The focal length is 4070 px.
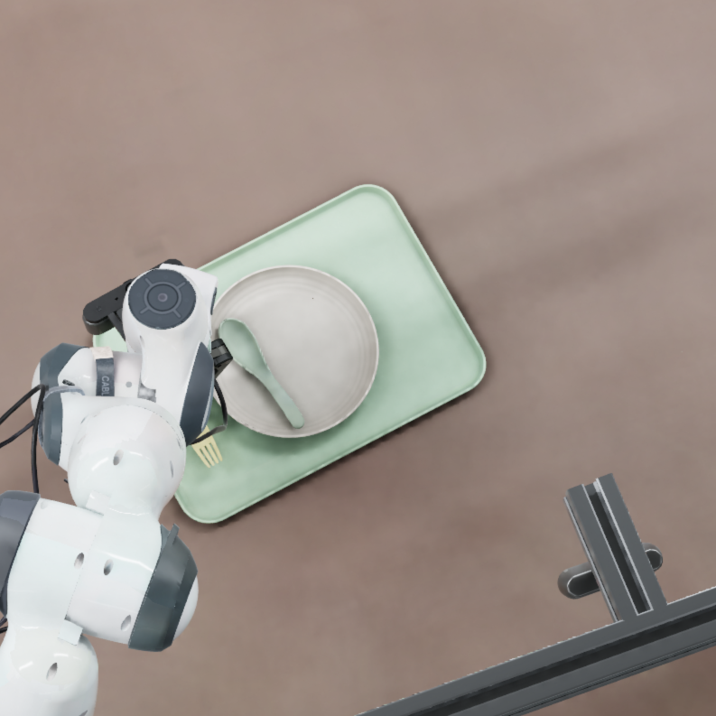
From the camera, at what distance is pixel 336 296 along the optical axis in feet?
14.805

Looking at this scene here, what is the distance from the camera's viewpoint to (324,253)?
14.890ft

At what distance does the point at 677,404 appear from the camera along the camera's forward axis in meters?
4.513

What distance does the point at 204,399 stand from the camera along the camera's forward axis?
414.0cm

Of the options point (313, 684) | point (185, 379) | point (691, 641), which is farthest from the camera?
point (313, 684)

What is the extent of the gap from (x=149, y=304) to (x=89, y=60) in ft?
1.834

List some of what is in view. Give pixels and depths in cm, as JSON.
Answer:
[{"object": "light green spoon", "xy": [237, 330], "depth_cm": 449.7}]

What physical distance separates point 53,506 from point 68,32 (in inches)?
37.71

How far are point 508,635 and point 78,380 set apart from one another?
61.4 cm

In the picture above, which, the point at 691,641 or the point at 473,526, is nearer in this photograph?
the point at 691,641

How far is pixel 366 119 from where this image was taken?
15.052 ft

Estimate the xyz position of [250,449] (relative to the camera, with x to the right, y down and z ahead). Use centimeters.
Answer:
(-11.8, 10.0, 447.4)

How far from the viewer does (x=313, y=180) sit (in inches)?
179.76

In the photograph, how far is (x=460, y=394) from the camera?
14.732ft

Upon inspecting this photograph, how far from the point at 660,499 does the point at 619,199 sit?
0.348 m

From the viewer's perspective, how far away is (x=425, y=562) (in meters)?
4.453

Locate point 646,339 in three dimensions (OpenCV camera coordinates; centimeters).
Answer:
(32.0, -2.0, 453.2)

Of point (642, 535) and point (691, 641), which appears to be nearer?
point (691, 641)
